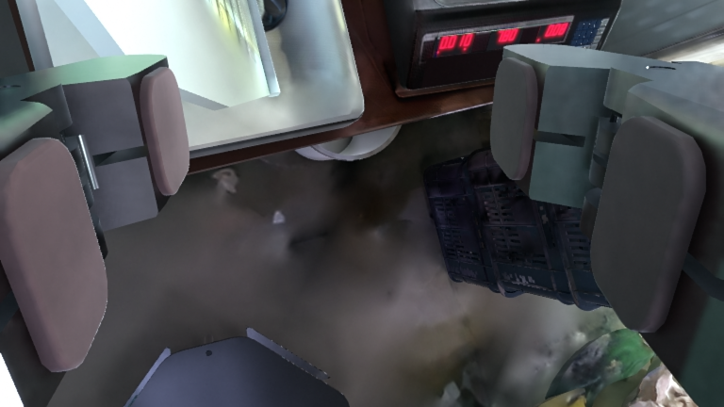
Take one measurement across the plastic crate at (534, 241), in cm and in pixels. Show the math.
True size ≈ 39.6 cm
Edges: (481, 147), (551, 298)
Apparent size = √((551 − 481)² + (298 − 147)²) = 166 px
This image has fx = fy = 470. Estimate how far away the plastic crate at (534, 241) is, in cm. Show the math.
Distance from the camera = focal length × true size ÷ apparent size = 470 × 39.6 ÷ 166 = 112.1 cm
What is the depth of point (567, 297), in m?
0.99
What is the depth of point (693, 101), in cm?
6.4
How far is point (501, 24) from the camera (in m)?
0.61
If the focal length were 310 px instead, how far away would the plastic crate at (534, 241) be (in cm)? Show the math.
Distance from the camera = focal length × true size ÷ apparent size = 310 × 39.6 ÷ 166 = 74.0 cm
